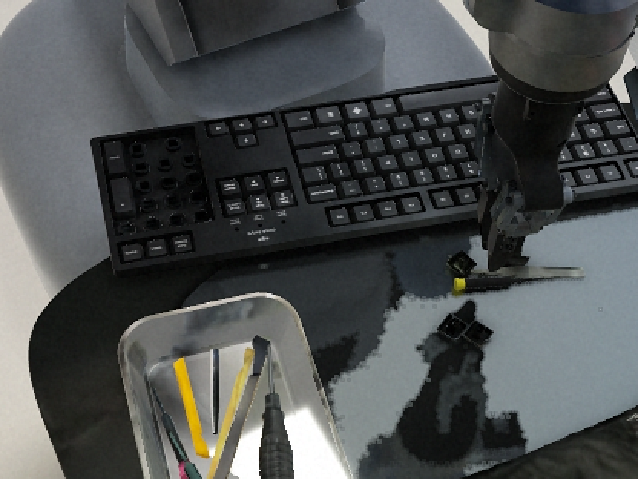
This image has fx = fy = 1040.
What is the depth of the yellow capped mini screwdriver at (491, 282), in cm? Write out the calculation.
Actual size ≈ 6.7 cm
Edges: (454, 284), (541, 280)
Apparent size = √((541 − 454)² + (284 − 280)²) = 87 px
Depth = focal length × actual size ÷ apparent size = 1040 × 6.7 ÷ 87 = 80.1 cm
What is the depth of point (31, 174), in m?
1.056
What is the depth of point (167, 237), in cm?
75.9
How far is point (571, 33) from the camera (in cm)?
51.0
